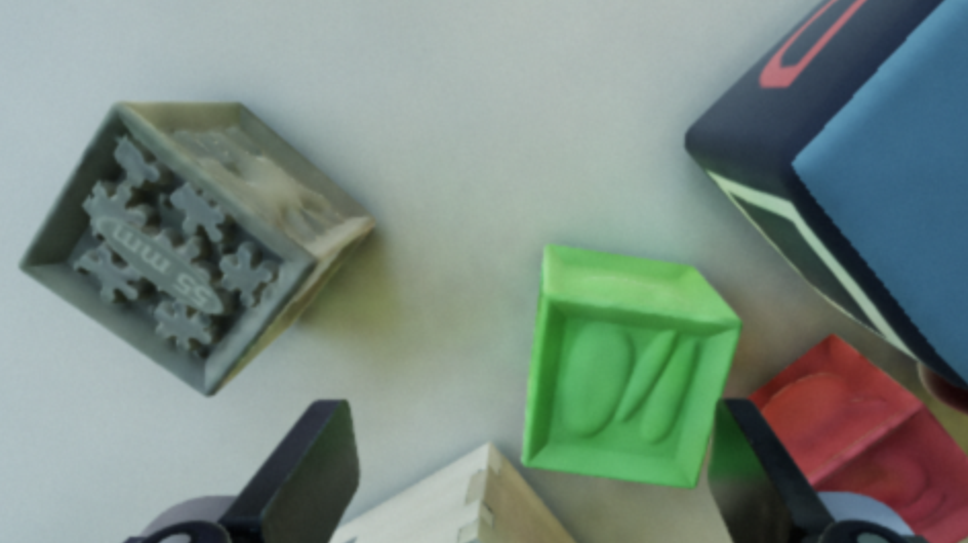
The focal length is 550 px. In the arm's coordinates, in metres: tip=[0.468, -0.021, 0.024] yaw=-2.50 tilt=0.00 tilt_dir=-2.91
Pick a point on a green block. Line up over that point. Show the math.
Green block: pixel (618, 384)
Where the gripper would land: (535, 366)
Offset right in the picture ≈ 0.023 m
Offset up in the picture ≈ -0.006 m
Picture right, in the arm's axes = (cos(yaw), sin(yaw)) = (cos(-2.50), sin(-2.50)) = (-0.801, -0.598)
Picture up, in the arm's axes = (-sin(yaw), cos(yaw)) = (0.598, -0.801)
Move = offset right × picture right + offset up × picture up = 0.023 × (-0.801, -0.598) + (-0.006) × (0.598, -0.801) = (-0.022, -0.009) m
Goal = tip + move = (0.468, -0.021) + (-0.022, -0.009) = (0.446, -0.030) m
Distance to move = √((-0.022)² + (-0.009)²) = 0.024 m
Lined up before moving (within 0.02 m)? 0.024 ≥ 0.02, so no
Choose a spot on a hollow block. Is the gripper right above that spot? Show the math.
Hollow block: pixel (204, 187)
Where the gripper would land: (535, 366)
Offset right in the picture ≈ -0.079 m
Offset up in the picture ≈ 0.048 m
Picture right, in the arm's axes = (cos(yaw), sin(yaw)) = (cos(-2.50), sin(-2.50)) = (-0.801, -0.598)
Picture up, in the arm's axes = (-sin(yaw), cos(yaw)) = (0.598, -0.801)
Move = offset right × picture right + offset up × picture up = -0.079 × (-0.801, -0.598) + 0.048 × (0.598, -0.801) = (0.092, 0.009) m
Goal = tip + move = (0.468, -0.021) + (0.092, 0.009) = (0.560, -0.012) m
Distance to move = √(0.092² + 0.009²) = 0.092 m
Lined up (within 0.02 m)? 0.092 ≥ 0.02, so no
